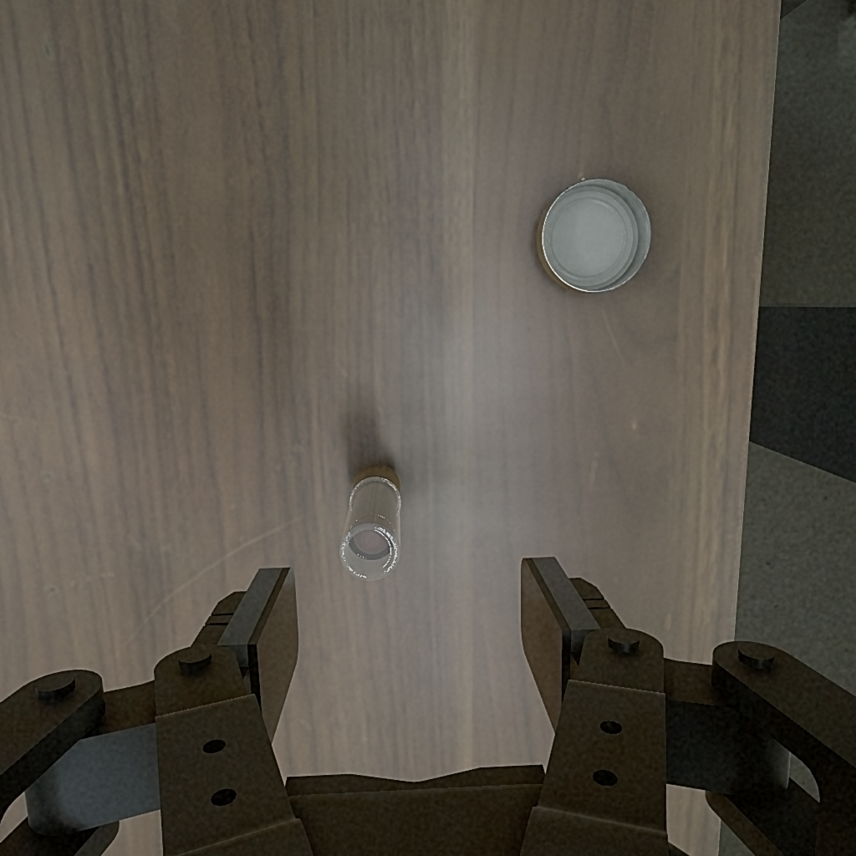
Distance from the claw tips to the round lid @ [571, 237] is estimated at 16.1 cm.
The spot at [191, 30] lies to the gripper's left.
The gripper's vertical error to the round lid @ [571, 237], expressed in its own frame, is 8.8 cm up.
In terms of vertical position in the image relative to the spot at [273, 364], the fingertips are further down.
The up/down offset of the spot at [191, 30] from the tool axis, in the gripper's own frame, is 15.6 cm up.
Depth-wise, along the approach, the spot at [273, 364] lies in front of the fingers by 12.1 cm.
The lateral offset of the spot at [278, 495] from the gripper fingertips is 4.9 cm left.
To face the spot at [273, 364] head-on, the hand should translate 4.9 cm left and 4.2 cm up.
